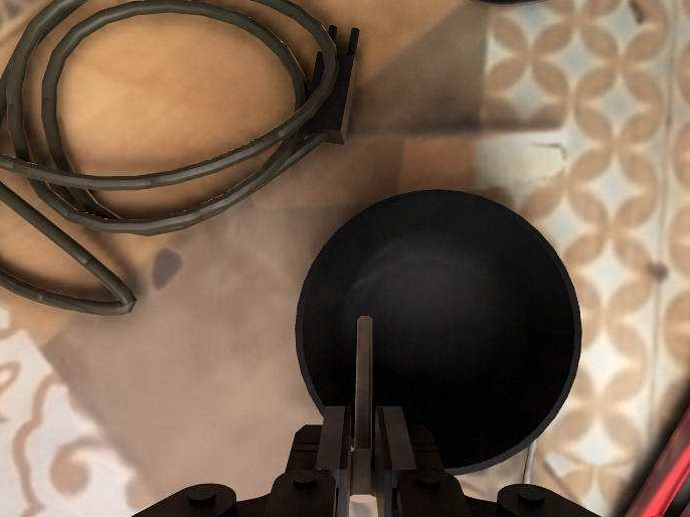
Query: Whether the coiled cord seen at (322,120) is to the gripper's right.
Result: No.
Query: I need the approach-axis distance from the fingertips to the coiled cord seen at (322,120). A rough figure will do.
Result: Around 11 cm to go.
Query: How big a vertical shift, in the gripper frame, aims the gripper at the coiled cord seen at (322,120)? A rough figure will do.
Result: Nudge it 9 cm up.
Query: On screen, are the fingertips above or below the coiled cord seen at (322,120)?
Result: In the picture, the fingertips are below the coiled cord seen at (322,120).
